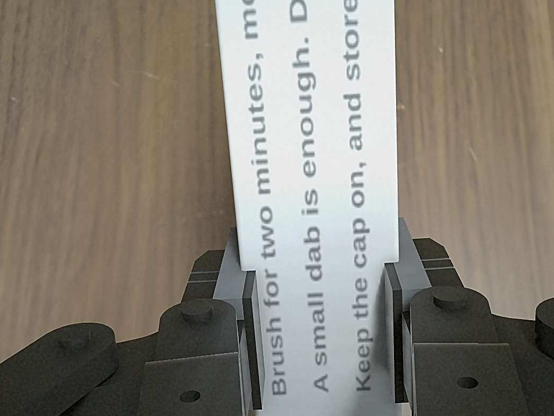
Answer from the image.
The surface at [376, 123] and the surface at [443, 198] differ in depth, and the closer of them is the surface at [376, 123].
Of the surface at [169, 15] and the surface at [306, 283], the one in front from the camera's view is the surface at [306, 283].
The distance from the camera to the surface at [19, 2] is 13.7 inches.
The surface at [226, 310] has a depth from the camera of 4.7 inches.
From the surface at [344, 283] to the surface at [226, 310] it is 1.0 inches.
